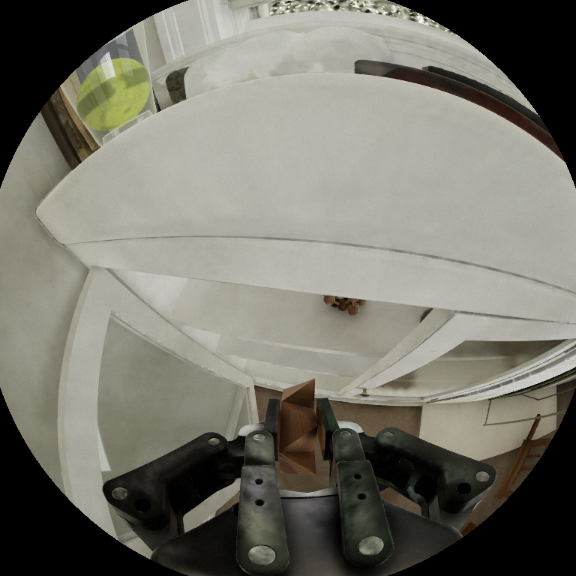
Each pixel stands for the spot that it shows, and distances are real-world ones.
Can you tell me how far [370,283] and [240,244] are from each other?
0.302ft

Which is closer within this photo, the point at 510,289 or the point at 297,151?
the point at 297,151

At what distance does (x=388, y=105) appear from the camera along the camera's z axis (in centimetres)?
4.6

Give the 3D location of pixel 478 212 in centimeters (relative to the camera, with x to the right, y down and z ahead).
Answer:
(8.9, -3.5, 6.5)

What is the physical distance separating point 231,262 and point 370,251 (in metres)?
0.098

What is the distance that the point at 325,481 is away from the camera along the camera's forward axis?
2.481 ft

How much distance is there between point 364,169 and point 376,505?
113mm

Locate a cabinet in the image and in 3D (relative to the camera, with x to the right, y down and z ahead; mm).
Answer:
(434, 349), at (177, 74, 204)

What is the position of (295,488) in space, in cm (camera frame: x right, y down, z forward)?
(3.8, 106.1, 75.0)

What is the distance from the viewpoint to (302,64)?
9.0cm

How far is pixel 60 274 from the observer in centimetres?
20.3

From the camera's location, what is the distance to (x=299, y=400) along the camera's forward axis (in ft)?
0.388

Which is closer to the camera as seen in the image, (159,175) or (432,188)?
(432,188)

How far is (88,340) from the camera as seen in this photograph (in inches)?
7.51

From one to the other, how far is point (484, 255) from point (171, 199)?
0.607ft

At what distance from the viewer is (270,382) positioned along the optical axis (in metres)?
1.024

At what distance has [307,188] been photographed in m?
0.084

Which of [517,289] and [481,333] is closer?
[517,289]
